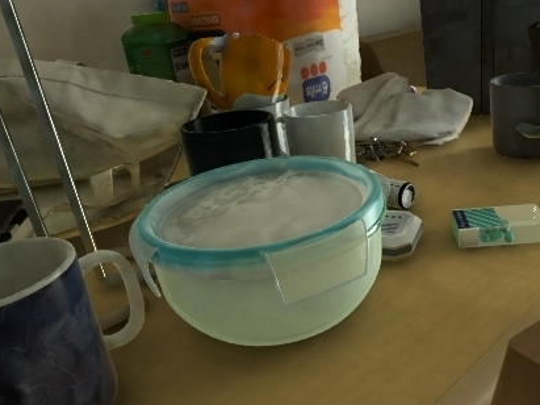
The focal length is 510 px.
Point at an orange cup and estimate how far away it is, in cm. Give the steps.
Location: (245, 75)
Edge pixels: (190, 71), (289, 71)
Size in pixels = 289 − 190 = 99 px
Actual size ≈ 11.6 cm
Depth = focal length × actual size / size in pixels = 510 × 11.6 / 99 = 59.8 cm
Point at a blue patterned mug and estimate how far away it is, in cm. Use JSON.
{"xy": [45, 391], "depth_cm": 24.8}
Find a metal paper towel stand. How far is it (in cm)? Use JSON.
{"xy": [19, 33], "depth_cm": 33.3}
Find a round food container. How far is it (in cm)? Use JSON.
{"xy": [258, 211], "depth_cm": 34.0}
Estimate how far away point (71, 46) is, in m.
0.906
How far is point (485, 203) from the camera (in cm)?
49.3
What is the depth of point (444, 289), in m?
0.365
